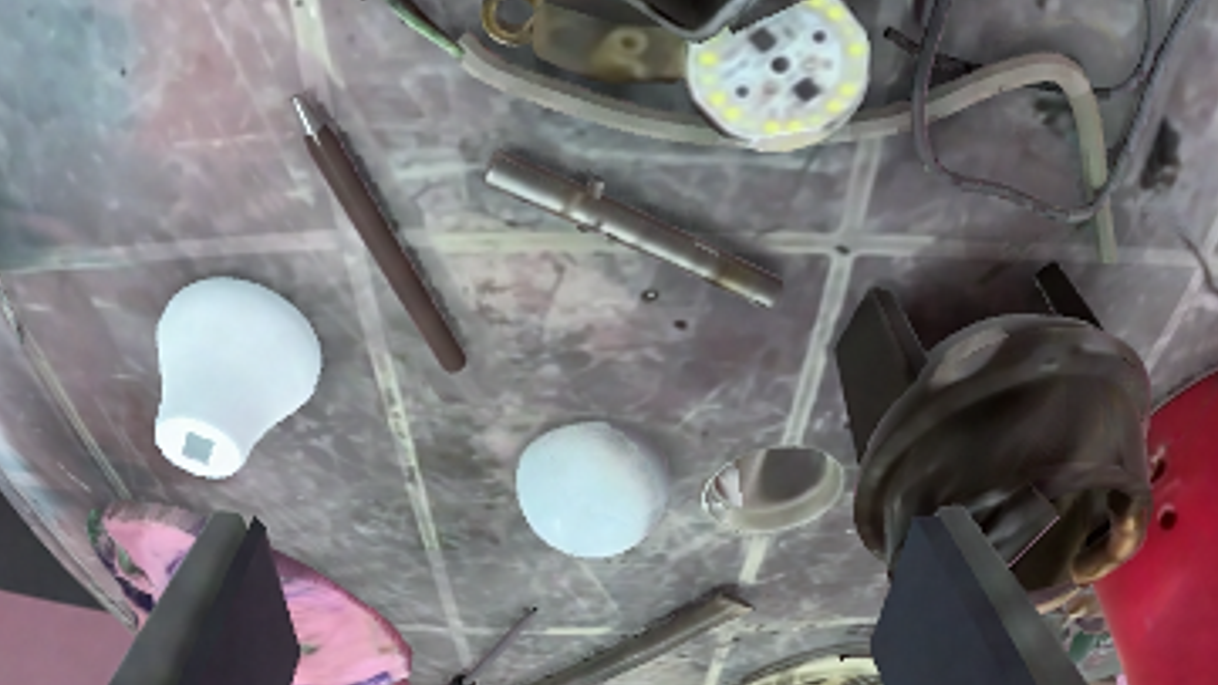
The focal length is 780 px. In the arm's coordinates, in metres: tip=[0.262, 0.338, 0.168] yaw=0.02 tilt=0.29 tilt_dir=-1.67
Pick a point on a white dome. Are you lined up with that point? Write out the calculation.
White dome: pixel (565, 484)
Spot straight below the gripper: (589, 72)
Offset right in the image ≈ -0.004 m
Offset up in the image ≈ -0.137 m
Image right, in the arm's axes = (cos(yaw), sin(yaw)) = (cos(0.02), sin(0.02)) = (1.000, 0.020)
Image up, in the arm's axes = (-sin(yaw), cos(yaw)) = (-0.020, 1.000)
Move = offset right × image right + offset up × image up = -0.004 × (1.000, 0.020) + (-0.137) × (-0.020, 1.000) = (-0.001, -0.137) m
Goal = tip + move = (0.262, 0.338) + (-0.001, -0.137) = (0.261, 0.201) m
Length of the move = √((-0.001)² + (-0.137)²) = 0.137 m
Lined up (within 0.02 m)? 0.137 ≥ 0.02, so no
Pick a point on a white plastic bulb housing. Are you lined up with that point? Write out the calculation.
White plastic bulb housing: pixel (237, 345)
Spot straight below the gripper: (589, 72)
Offset right in the image ≈ -0.104 m
Offset up in the image ≈ -0.075 m
Image right, in the arm's axes = (cos(yaw), sin(yaw)) = (cos(0.02), sin(0.02)) = (1.000, 0.020)
Image up, in the arm's axes = (-sin(yaw), cos(yaw)) = (-0.020, 1.000)
Move = offset right × image right + offset up × image up = -0.104 × (1.000, 0.020) + (-0.075) × (-0.020, 1.000) = (-0.102, -0.077) m
Goal = tip + move = (0.262, 0.338) + (-0.102, -0.077) = (0.160, 0.261) m
Length of the move = √((-0.102)² + (-0.077)²) = 0.128 m
Lined up (within 0.02 m)? 0.128 ≥ 0.02, so no
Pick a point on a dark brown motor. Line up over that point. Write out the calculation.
Dark brown motor: pixel (973, 423)
Spot straight below the gripper: (589, 72)
Offset right in the image ≈ 0.099 m
Offset up in the image ≈ -0.057 m
Image right, in the arm's axes = (cos(yaw), sin(yaw)) = (cos(0.02), sin(0.02)) = (1.000, 0.020)
Image up, in the arm's axes = (-sin(yaw), cos(yaw)) = (-0.020, 1.000)
Move = offset right × image right + offset up × image up = 0.099 × (1.000, 0.020) + (-0.057) × (-0.020, 1.000) = (0.100, -0.055) m
Goal = tip + move = (0.262, 0.338) + (0.100, -0.055) = (0.362, 0.283) m
Length of the move = √(0.100² + (-0.055)²) = 0.114 m
Lined up already (within 0.02 m)? 0.114 ≥ 0.02, so no
